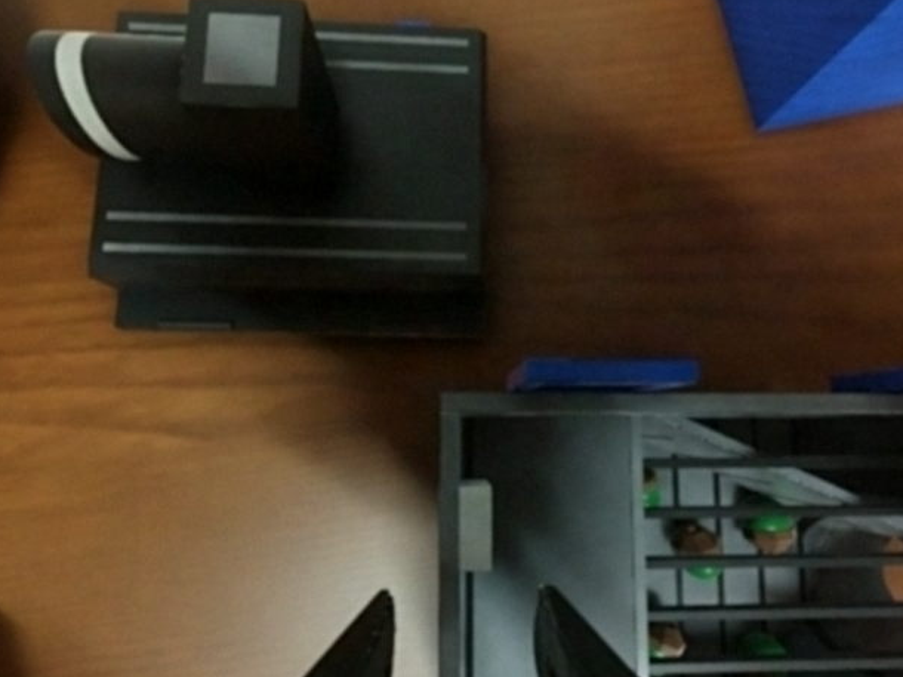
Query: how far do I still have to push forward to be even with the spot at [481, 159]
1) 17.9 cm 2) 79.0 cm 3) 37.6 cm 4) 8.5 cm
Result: 4
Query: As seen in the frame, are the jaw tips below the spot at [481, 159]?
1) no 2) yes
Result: 2
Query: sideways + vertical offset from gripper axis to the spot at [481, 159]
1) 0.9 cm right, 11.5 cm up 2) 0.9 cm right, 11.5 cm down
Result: 1
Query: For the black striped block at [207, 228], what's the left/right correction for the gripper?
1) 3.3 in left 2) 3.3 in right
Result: 1
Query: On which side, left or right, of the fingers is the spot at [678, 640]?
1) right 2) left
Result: 1
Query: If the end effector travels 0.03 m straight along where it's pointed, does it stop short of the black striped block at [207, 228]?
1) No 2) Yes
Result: 2
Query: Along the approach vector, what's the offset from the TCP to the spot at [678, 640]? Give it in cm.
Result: 2.3 cm.
